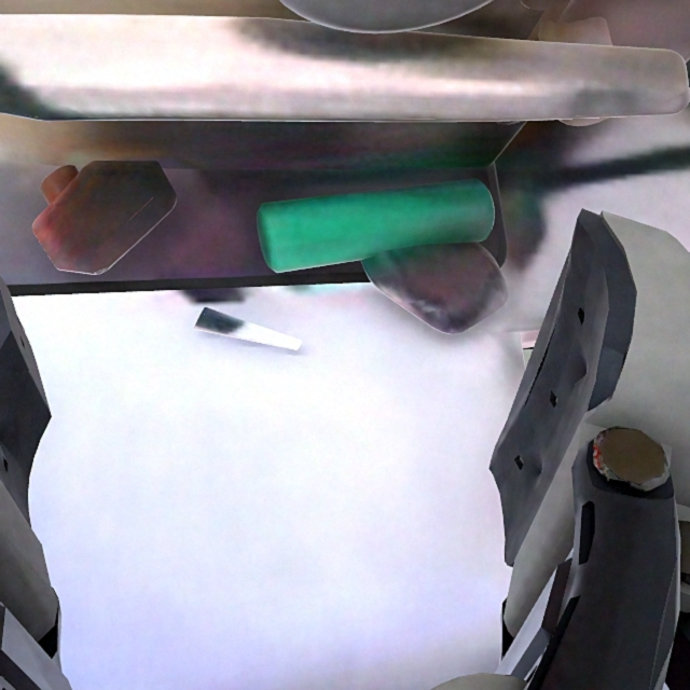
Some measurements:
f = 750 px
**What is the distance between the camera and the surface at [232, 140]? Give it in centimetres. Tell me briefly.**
Along the camera's viewing axis, the surface at [232, 140] is 18 centimetres out.

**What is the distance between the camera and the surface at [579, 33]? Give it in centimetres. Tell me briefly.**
Along the camera's viewing axis, the surface at [579, 33] is 14 centimetres out.

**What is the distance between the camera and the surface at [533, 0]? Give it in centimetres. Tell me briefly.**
Along the camera's viewing axis, the surface at [533, 0] is 13 centimetres out.

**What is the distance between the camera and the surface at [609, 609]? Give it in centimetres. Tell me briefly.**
Along the camera's viewing axis, the surface at [609, 609] is 7 centimetres out.

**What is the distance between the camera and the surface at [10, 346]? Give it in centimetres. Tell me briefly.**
Along the camera's viewing axis, the surface at [10, 346] is 11 centimetres out.

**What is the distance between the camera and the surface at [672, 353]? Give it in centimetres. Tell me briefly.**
Along the camera's viewing axis, the surface at [672, 353] is 8 centimetres out.

